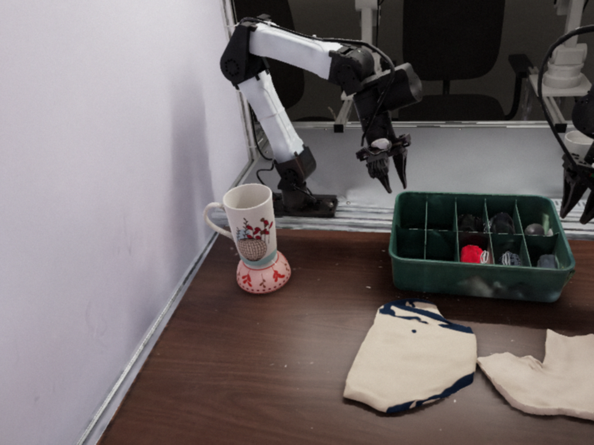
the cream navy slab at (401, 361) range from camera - 0.728 m
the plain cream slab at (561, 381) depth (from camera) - 0.681 m
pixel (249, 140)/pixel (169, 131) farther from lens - pixel (249, 140)
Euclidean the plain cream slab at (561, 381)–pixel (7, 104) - 0.859 m
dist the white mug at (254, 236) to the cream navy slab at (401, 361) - 0.333 m
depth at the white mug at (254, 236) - 0.844 m
